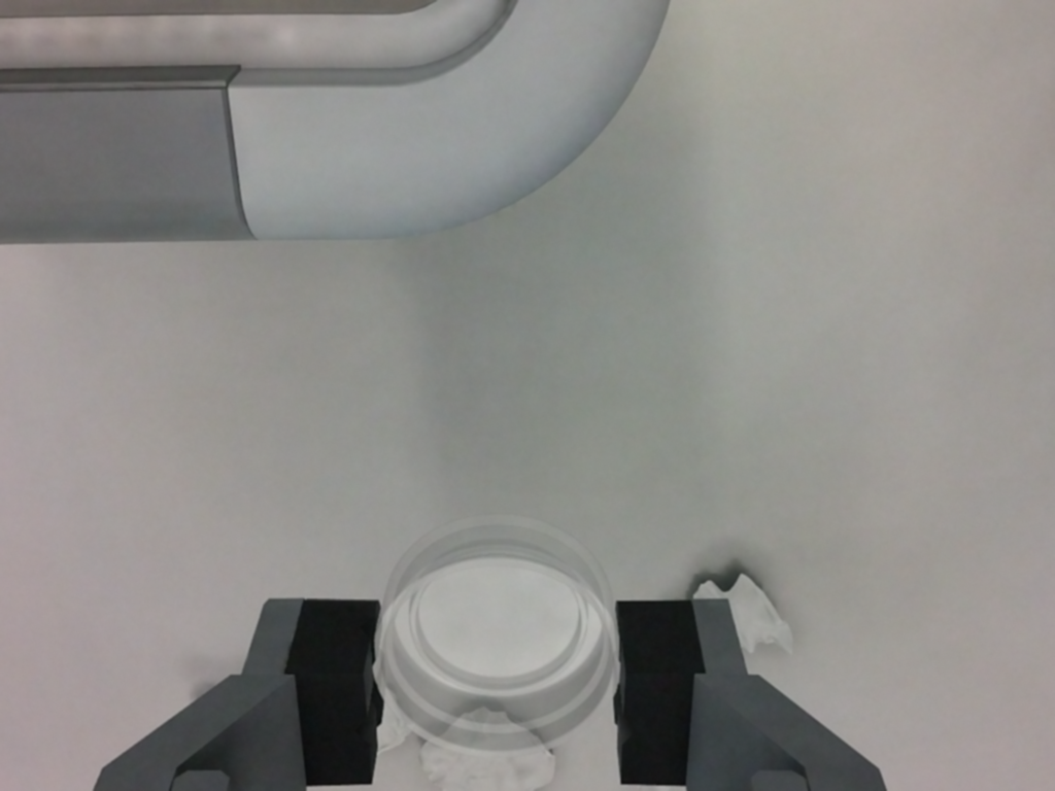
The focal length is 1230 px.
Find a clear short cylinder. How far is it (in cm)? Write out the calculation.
Position in the image: (504, 593)
Endpoints: (496, 512), (496, 757)
Span in pixels = 757 - 512 = 245 px
Actual span: about 3.4 cm
Distance = focal length * actual span / span in pixels = 1230 * 3.4 / 245 = 17.1 cm
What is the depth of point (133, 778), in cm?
12.7
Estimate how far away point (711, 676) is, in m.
0.14
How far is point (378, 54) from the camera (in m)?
0.16
